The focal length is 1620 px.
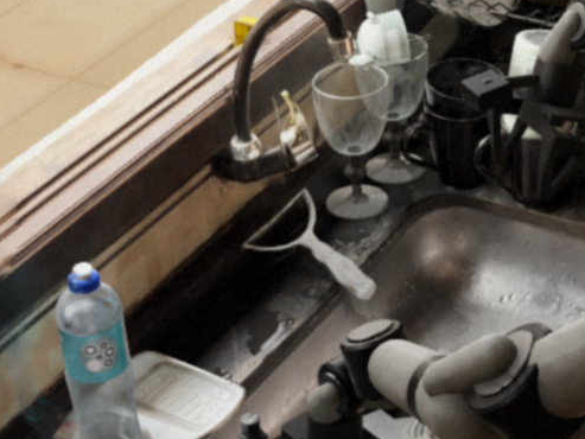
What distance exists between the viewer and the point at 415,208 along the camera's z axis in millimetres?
2061

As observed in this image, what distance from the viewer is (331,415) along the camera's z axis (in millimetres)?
1591

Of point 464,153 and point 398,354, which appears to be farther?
point 464,153

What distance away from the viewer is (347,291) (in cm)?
195.8

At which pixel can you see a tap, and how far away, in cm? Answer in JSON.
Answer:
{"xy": [242, 148], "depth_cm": 184.1}

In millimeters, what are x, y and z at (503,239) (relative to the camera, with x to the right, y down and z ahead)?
(271, 25, 2073)

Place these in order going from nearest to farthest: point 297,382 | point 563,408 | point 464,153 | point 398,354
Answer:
point 563,408 → point 398,354 → point 297,382 → point 464,153

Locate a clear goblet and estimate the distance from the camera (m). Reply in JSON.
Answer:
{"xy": [343, 103], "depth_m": 1.935}

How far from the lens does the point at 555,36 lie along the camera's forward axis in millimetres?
1705

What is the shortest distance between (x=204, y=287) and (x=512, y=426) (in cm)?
69.3

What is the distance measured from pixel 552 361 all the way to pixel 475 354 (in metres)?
0.067

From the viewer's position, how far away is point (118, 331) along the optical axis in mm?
1570

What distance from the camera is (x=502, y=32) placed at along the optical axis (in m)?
2.432

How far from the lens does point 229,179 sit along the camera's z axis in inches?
73.92

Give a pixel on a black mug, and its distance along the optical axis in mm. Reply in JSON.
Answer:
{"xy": [453, 141], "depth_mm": 2020}

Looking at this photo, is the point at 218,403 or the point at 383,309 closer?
the point at 218,403

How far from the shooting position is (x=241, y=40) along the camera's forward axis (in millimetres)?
1963

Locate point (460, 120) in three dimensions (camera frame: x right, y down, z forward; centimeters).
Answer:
(20.8, -12.2, 199.8)

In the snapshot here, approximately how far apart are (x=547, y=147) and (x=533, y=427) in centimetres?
54.4

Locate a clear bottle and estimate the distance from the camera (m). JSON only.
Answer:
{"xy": [80, 326], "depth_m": 1.546}

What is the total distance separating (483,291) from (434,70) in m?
0.293
